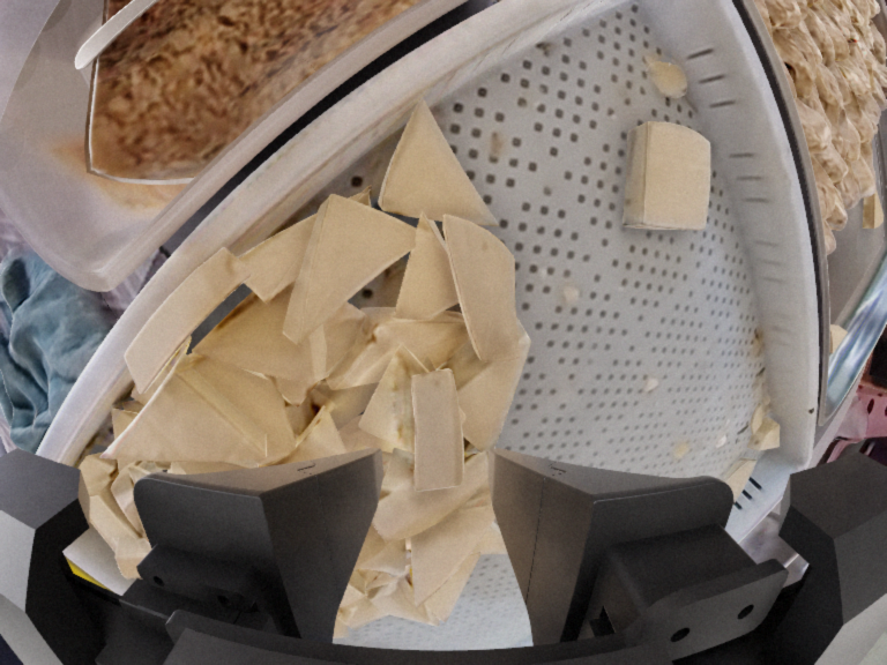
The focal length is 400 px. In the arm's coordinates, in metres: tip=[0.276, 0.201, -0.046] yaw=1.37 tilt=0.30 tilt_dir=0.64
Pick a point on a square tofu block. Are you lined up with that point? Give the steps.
Square tofu block: pixel (672, 173)
Going straight down, the gripper lands at: (423, 422)
Error right in the image ≈ 0.132 m
Error up in the image ≈ 0.097 m
Image right, in the arm's axes = (cos(yaw), sin(yaw)) = (cos(1.37), sin(1.37)) = (0.199, 0.980)
Image up, in the arm's axes = (-sin(yaw), cos(yaw)) = (-0.980, 0.199)
Move = error right * image right + error up * image up = 0.132 * (0.199, 0.980) + 0.097 * (-0.980, 0.199) = (-0.069, 0.149) m
New position = tip + move = (0.276, 0.201) + (-0.069, 0.149) = (0.207, 0.350) m
Length of the move = sqrt((-0.069)^2 + 0.149^2) = 0.164 m
Lined up (within 0.02 m)? 0.164 >= 0.02, so no
